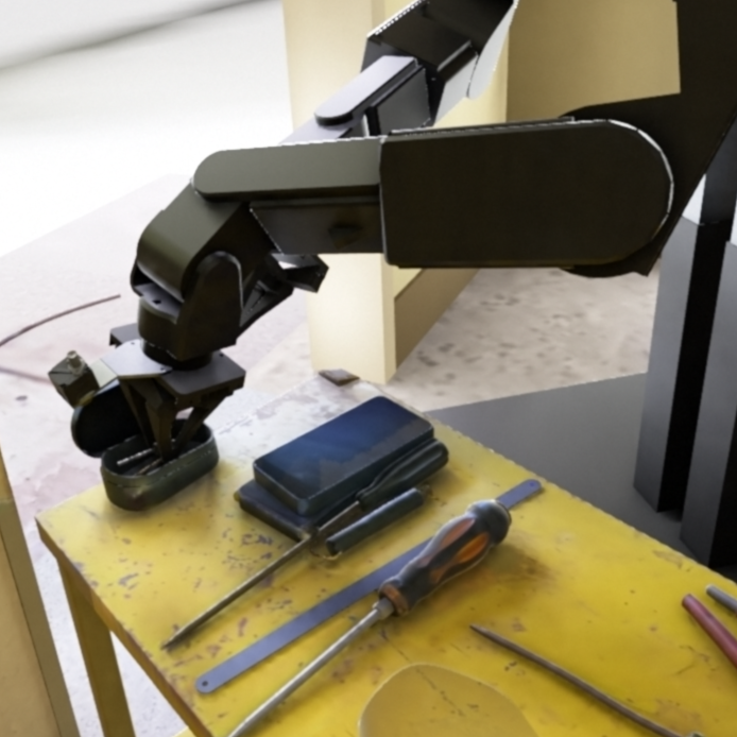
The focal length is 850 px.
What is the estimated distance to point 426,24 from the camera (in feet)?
3.08

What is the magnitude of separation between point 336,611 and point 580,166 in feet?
1.07

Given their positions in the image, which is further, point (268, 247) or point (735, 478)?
point (735, 478)

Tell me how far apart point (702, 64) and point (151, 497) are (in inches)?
19.32

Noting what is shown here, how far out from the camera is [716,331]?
84.2 centimetres

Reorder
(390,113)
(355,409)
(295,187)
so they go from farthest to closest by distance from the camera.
1. (390,113)
2. (355,409)
3. (295,187)

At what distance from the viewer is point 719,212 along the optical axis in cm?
83.9

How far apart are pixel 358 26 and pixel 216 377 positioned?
3.160 ft

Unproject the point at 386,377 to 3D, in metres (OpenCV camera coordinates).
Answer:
(0.033, 0.016, 1.750)

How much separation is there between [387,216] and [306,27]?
1.05 meters

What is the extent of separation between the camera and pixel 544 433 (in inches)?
45.47

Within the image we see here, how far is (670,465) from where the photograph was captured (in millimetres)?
984

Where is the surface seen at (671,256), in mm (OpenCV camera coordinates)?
(306, -115, 888)

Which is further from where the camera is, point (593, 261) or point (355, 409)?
point (355, 409)

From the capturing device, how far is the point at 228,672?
1.787 ft

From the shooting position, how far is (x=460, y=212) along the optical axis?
1.674 ft

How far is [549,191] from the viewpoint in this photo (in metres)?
0.49
